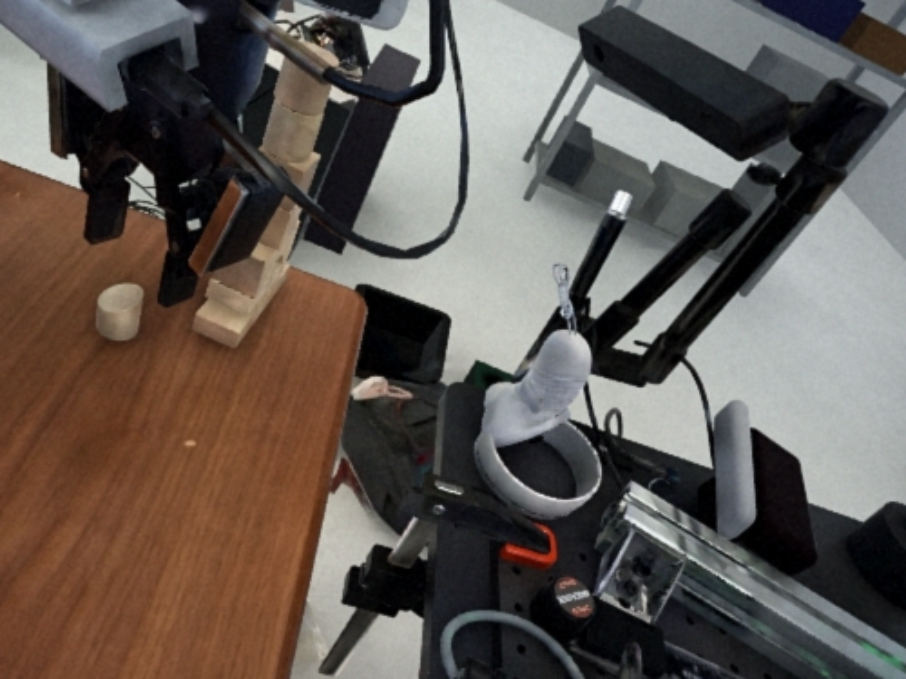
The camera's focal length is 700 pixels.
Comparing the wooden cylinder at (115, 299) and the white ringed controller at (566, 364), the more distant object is the white ringed controller.
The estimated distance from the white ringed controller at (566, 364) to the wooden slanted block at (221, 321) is 22.6 centimetres.
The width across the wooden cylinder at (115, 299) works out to 2.4 centimetres.
